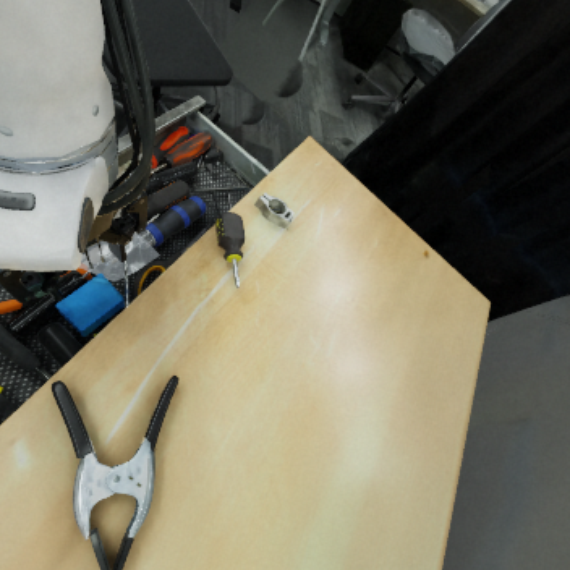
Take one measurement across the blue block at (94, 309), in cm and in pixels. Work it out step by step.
Real size ≈ 5.0 cm
Edge pixels: (78, 288), (104, 322)
Size in the image = √((104 − 78)² + (322 − 288)²) = 43 px
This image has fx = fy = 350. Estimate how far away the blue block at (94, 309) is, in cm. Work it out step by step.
Distance = focal length × real size ÷ size in the image = 350 × 5.0 ÷ 43 = 40.7 cm
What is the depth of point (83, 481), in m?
0.263
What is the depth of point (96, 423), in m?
0.302
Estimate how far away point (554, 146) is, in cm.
124.6
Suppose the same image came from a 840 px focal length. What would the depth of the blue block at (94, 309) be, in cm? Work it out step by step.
Distance = focal length × real size ÷ size in the image = 840 × 5.0 ÷ 43 = 97.7 cm
